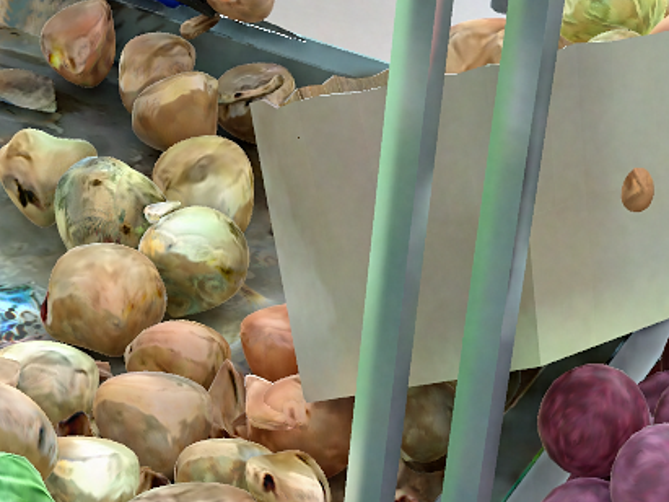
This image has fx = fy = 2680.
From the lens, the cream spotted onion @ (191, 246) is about 2.2 m away.
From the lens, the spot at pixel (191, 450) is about 2.0 m away.
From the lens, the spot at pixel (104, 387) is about 2.0 m away.
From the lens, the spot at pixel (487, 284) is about 1.6 m away.
